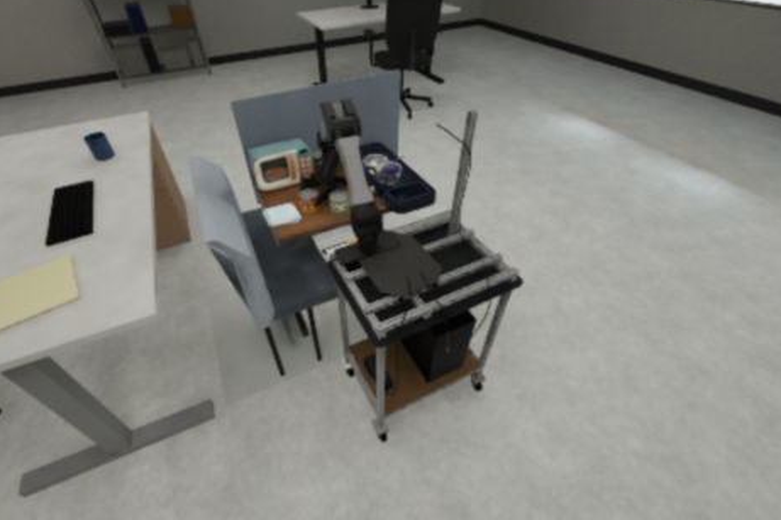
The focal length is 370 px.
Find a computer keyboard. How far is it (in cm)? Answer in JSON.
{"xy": [80, 195], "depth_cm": 134.0}
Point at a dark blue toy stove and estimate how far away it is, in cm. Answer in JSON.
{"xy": [402, 193], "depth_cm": 135.2}
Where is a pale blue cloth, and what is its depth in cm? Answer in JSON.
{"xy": [280, 210], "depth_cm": 130.7}
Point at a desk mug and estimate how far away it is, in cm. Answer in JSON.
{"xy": [102, 151], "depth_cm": 154.5}
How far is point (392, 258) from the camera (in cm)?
109.6
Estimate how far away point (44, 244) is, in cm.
117.1
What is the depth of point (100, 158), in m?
1.558
